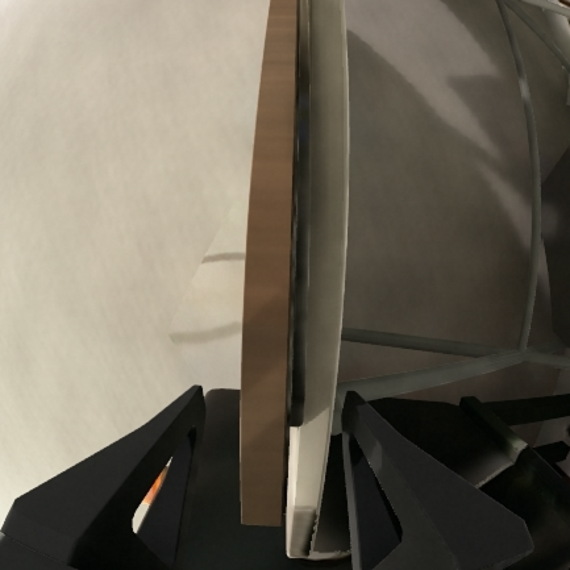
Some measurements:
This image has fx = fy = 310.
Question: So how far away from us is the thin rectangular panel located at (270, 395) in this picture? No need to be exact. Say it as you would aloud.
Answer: Seven centimetres

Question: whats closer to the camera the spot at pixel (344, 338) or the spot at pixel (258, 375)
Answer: The spot at pixel (258, 375)

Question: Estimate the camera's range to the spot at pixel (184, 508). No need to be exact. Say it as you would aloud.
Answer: Seven centimetres

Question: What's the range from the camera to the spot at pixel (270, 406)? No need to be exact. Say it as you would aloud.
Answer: Seven centimetres

